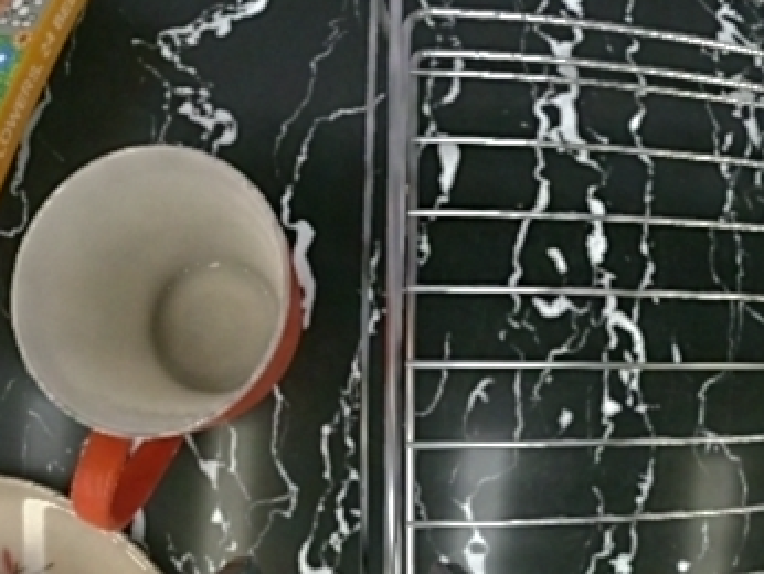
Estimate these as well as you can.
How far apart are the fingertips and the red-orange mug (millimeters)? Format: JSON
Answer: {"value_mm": 159}
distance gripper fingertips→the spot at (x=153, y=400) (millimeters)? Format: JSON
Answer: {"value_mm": 126}
